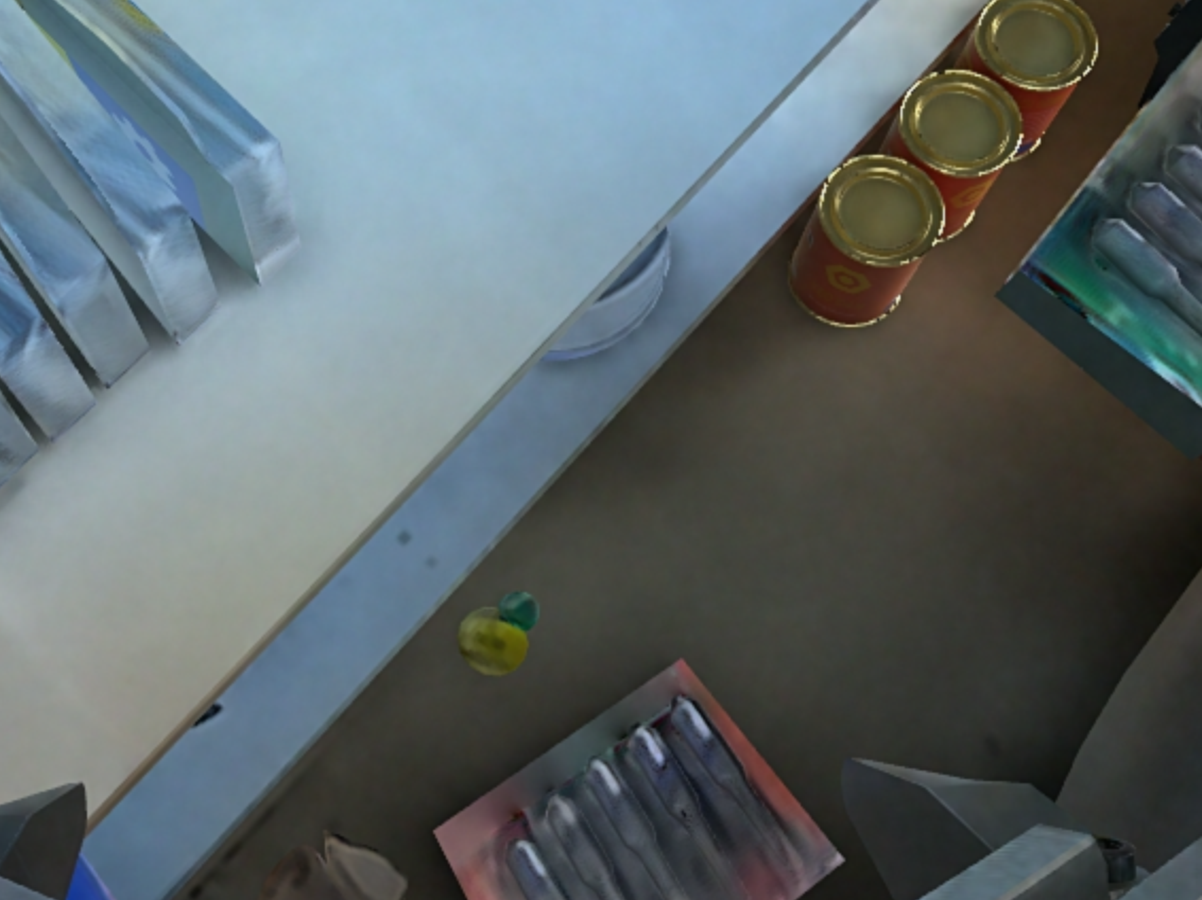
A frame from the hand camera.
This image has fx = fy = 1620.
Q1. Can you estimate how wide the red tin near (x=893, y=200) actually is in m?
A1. Somewhere near 0.052 metres.

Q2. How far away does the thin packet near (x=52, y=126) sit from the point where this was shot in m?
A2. I'd say 0.340 metres.

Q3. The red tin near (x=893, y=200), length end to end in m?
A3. Maybe 0.086 metres.

